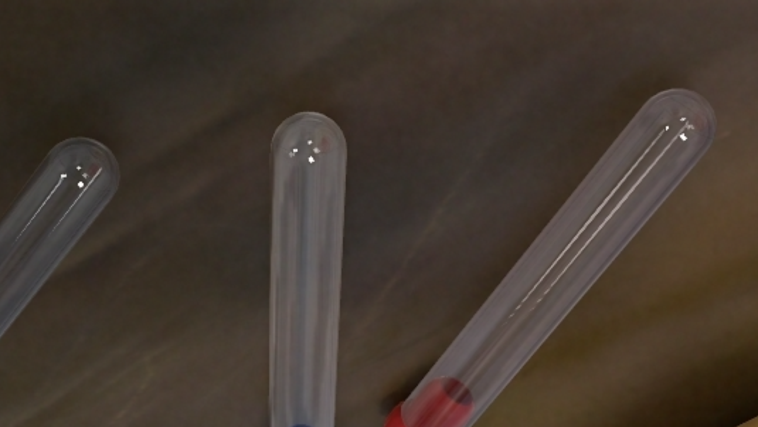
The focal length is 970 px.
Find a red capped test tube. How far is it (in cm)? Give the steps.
Position in the image: (466, 363)
Edge pixels: (531, 244), (586, 290)
Size in pixels = sqrt((586 - 531)^2 + (290 - 244)^2) = 72 px
Actual size: about 1.1 cm
Depth = focal length * actual size / size in pixels = 970 * 1.1 / 72 = 14.8 cm
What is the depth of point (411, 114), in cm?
14.7
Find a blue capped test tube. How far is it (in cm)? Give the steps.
Position in the image: (293, 158)
Edge pixels: (269, 304), (339, 305)
Size in pixels = sqrt((339 - 269)^2 + (305 - 304)^2) = 70 px
Actual size: about 1.1 cm
Depth = focal length * actual size / size in pixels = 970 * 1.1 / 70 = 15.2 cm
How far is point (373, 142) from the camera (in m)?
0.15
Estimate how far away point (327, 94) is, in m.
0.14
